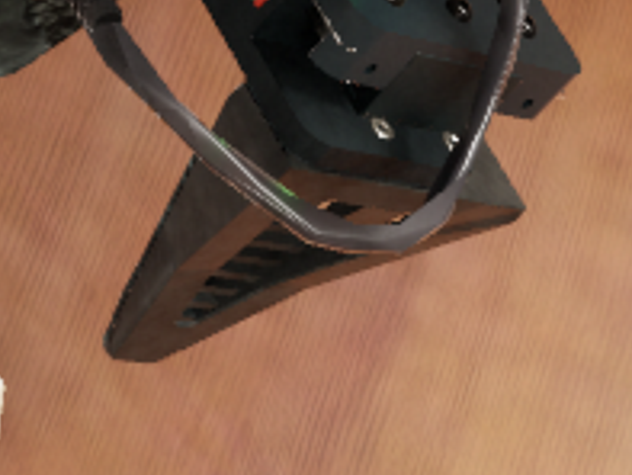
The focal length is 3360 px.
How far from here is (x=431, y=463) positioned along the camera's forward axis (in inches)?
30.38

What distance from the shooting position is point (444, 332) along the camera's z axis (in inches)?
31.17

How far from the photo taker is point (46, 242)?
78.9 centimetres

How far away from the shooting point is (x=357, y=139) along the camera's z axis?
23.50 inches

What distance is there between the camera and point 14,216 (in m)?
0.792

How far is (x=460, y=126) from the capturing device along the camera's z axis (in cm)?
62.1

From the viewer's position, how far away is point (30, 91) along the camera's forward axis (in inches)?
31.96

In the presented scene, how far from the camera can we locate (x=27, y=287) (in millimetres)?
782
